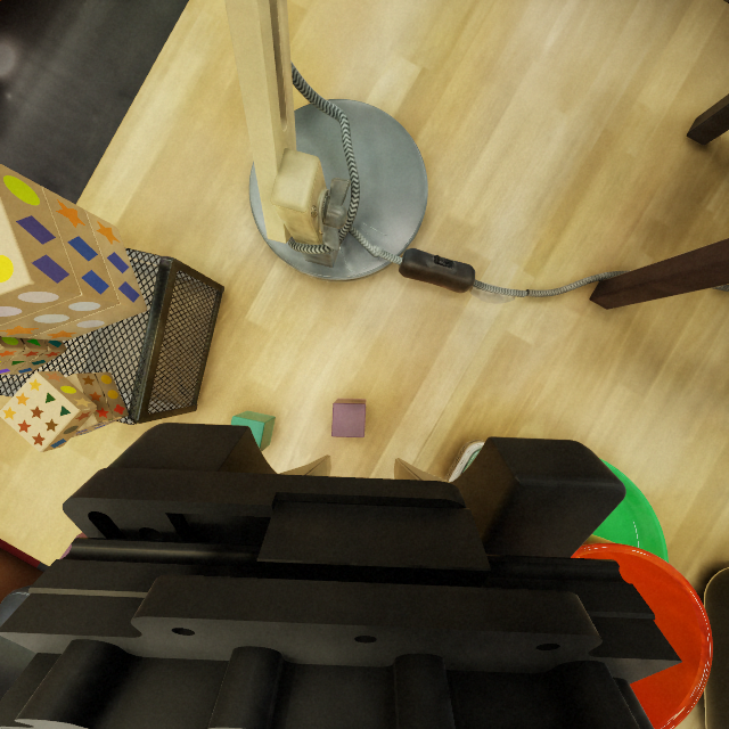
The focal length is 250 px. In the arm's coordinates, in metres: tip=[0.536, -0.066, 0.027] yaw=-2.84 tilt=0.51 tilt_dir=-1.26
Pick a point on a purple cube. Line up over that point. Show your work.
Purple cube: at (350, 426)
Where the gripper would land: (363, 433)
Gap right in the picture ≈ -0.011 m
Gap up in the picture ≈ 0.013 m
Picture right, in the arm's axes = (cos(yaw), sin(yaw)) = (cos(-2.84), sin(-2.84)) = (-0.955, -0.297)
Picture up, in the arm's axes = (-sin(yaw), cos(yaw)) = (0.297, -0.955)
Move = gap right · picture right + gap up · picture up = -0.011 · (-0.955, -0.297) + 0.013 · (0.297, -0.955) = (0.014, -0.009) m
Goal = tip + move = (0.536, -0.066) + (0.014, -0.009) = (0.550, -0.075) m
Distance to move = √(0.014² + (-0.009)²) = 0.017 m
Lined up before moving (within 0.02 m)? 0.017 < 0.02, so yes
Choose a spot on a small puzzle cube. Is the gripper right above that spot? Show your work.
Small puzzle cube: at (40, 354)
Where the gripper would land: (363, 433)
Gap right in the picture ≈ -0.192 m
Gap up in the picture ≈ 0.059 m
Picture right, in the arm's axes = (cos(yaw), sin(yaw)) = (cos(-2.84), sin(-2.84)) = (-0.955, -0.297)
Picture up, in the arm's axes = (-sin(yaw), cos(yaw)) = (0.297, -0.955)
Move = gap right · picture right + gap up · picture up = -0.192 · (-0.955, -0.297) + 0.059 · (0.297, -0.955) = (0.201, 0.001) m
Goal = tip + move = (0.536, -0.066) + (0.201, 0.001) = (0.737, -0.065) m
Distance to move = √(0.201² + 0.001²) = 0.201 m
Lined up (within 0.02 m)? 0.201 ≥ 0.02, so no
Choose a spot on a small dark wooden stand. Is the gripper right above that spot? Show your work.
Small dark wooden stand: at (697, 261)
Where the gripper would land: (363, 433)
Gap right in the picture ≈ 0.190 m
Gap up in the picture ≈ 0.130 m
Picture right, in the arm's axes = (cos(yaw), sin(yaw)) = (cos(-2.84), sin(-2.84)) = (-0.955, -0.297)
Picture up, in the arm's axes = (-sin(yaw), cos(yaw)) = (0.297, -0.955)
Move = gap right · picture right + gap up · picture up = 0.190 · (-0.955, -0.297) + 0.130 · (0.297, -0.955) = (-0.143, -0.181) m
Goal = tip + move = (0.536, -0.066) + (-0.143, -0.181) = (0.393, -0.247) m
Distance to move = √((-0.143)² + (-0.181)²) = 0.231 m
Lined up (within 0.02 m)? 0.231 ≥ 0.02, so no
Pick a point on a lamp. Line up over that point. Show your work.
Lamp: at (358, 219)
Where the gripper would land: (363, 433)
Gap right in the picture ≈ -0.012 m
Gap up in the picture ≈ 0.178 m
Picture right, in the arm's axes = (cos(yaw), sin(yaw)) = (cos(-2.84), sin(-2.84)) = (-0.955, -0.297)
Picture up, in the arm's axes = (-sin(yaw), cos(yaw)) = (0.297, -0.955)
Move = gap right · picture right + gap up · picture up = -0.012 · (-0.955, -0.297) + 0.178 · (0.297, -0.955) = (0.064, -0.166) m
Goal = tip + move = (0.536, -0.066) + (0.064, -0.166) = (0.600, -0.232) m
Distance to move = √(0.064² + (-0.166)²) = 0.178 m
Lined up before moving (within 0.02 m)? 0.178 ≥ 0.02, so no
